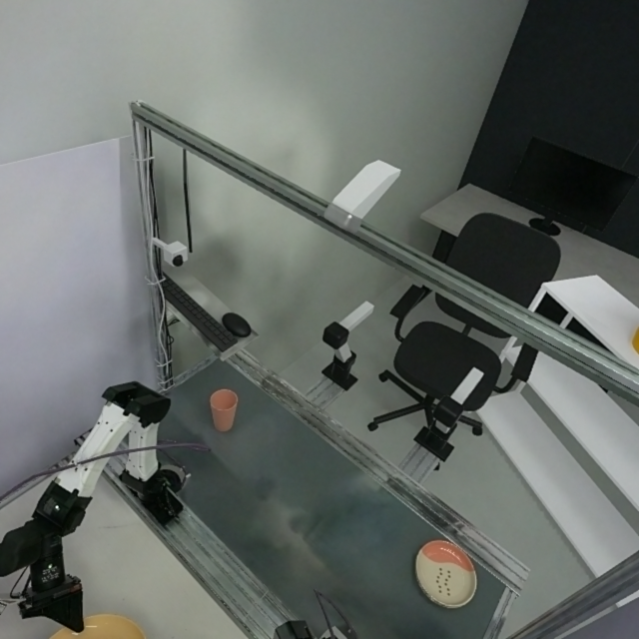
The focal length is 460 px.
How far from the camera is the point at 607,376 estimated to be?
0.573 metres

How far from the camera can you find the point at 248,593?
1132 mm

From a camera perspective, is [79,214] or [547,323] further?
[79,214]

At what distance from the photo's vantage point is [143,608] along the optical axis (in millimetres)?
1078

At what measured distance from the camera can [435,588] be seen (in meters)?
1.189

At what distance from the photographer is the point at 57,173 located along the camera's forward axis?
3.030ft

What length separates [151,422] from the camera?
3.412 ft

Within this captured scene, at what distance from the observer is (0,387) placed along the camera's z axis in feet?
3.530

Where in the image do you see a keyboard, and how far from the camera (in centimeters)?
(193,308), 134.8 centimeters

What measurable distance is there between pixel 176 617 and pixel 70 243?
890mm

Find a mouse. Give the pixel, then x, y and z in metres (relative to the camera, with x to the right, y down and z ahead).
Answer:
[237,329], at (-0.237, 0.030, 1.334)

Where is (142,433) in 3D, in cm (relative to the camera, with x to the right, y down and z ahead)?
(-40.3, 26.0, 105.3)

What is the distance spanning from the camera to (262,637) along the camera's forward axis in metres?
1.070

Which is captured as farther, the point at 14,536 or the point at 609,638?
the point at 14,536

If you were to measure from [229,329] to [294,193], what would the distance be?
667 millimetres

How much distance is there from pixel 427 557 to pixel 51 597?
886 millimetres

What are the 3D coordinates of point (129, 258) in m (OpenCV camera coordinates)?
(-0.485, -0.157, 1.181)

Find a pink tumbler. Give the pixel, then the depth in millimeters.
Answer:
(226, 406), 1458 millimeters

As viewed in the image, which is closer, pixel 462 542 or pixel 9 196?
pixel 9 196

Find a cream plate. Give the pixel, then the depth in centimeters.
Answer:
(444, 560), 124.5 centimeters

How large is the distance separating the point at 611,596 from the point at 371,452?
0.822 m
